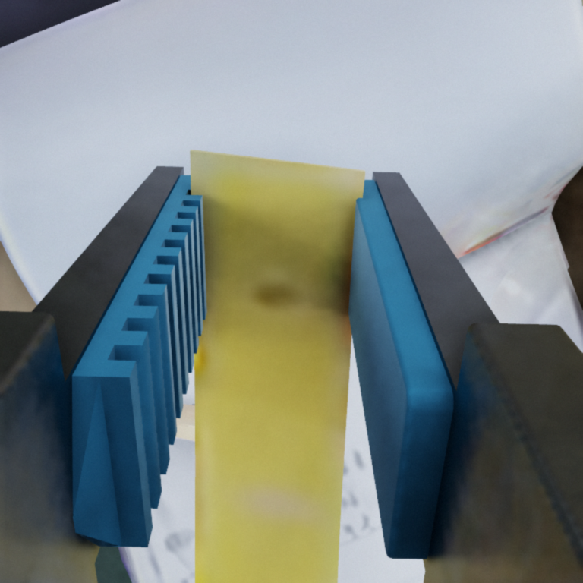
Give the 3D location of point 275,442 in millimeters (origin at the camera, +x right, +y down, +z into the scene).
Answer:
(-2, 21, 89)

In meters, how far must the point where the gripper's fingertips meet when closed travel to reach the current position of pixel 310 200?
0.012

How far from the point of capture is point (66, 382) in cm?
4.2

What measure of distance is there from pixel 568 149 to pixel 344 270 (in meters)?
0.084

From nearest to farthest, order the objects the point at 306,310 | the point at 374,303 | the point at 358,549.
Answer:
the point at 374,303 → the point at 306,310 → the point at 358,549

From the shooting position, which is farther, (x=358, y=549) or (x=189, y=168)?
(x=358, y=549)

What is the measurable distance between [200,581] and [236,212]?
5.2 cm

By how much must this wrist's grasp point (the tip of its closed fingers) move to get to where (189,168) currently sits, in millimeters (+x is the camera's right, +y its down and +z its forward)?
(-20, -18, 51)

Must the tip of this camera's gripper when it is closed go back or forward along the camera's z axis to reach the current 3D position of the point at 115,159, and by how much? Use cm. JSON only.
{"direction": "forward", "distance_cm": 4.9}

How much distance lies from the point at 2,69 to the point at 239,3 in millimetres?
51

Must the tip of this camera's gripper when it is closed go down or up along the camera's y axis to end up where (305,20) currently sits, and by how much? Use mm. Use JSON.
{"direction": "up", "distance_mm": 47}

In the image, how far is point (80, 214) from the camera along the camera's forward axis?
142 millimetres

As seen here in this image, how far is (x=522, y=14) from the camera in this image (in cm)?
12.9

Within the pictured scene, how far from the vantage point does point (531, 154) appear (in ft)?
0.459

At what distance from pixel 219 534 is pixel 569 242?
0.459ft

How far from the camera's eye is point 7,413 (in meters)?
0.033

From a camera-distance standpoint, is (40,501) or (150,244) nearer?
(40,501)

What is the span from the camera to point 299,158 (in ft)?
0.451

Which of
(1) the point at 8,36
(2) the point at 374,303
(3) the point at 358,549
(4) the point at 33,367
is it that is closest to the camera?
(4) the point at 33,367

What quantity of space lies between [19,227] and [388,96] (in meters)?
0.085

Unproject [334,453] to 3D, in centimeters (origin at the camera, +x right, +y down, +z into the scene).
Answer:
(0.6, 2.2, 8.9)

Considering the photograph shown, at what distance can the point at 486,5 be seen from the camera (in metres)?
0.128

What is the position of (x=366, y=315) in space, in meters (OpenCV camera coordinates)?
(0.008, 0.002, 0.065)

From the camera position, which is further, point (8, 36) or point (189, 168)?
point (8, 36)

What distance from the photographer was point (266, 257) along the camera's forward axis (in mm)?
81

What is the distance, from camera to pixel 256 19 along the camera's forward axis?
132mm

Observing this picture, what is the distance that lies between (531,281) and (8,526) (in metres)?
0.162
